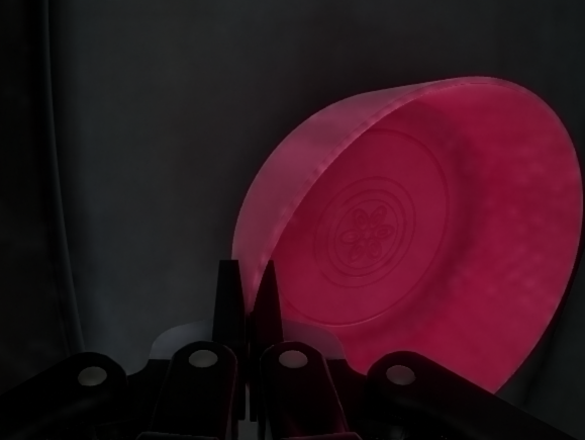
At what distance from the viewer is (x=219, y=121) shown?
0.15 m

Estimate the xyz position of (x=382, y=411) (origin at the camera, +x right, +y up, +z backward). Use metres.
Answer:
(0.016, -0.032, -0.075)

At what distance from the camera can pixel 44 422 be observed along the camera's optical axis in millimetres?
62

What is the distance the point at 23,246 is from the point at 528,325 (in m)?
0.17

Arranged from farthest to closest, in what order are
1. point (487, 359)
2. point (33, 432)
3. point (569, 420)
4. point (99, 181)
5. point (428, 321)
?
point (569, 420) > point (428, 321) > point (487, 359) > point (99, 181) > point (33, 432)

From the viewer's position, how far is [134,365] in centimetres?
17.4

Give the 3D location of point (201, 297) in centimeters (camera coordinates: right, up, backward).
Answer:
(-3.3, -2.9, -17.3)

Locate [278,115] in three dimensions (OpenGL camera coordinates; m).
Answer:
(-0.004, 0.034, -0.155)

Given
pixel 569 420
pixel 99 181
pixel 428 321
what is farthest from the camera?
pixel 569 420

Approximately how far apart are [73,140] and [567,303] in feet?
0.97

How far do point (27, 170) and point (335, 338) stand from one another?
3.55 inches

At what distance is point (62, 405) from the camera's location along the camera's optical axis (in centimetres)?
6.5

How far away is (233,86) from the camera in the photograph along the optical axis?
5.74 inches

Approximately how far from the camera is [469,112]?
140 millimetres

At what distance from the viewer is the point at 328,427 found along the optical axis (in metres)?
0.07

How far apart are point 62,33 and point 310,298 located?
11.8cm

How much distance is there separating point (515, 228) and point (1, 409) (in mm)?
165

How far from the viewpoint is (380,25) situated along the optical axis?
0.510ft

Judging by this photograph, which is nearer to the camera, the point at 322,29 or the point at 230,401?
the point at 230,401

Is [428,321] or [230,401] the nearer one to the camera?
[230,401]

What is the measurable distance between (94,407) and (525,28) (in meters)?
0.21

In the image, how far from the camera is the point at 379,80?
0.16m

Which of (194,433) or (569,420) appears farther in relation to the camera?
(569,420)
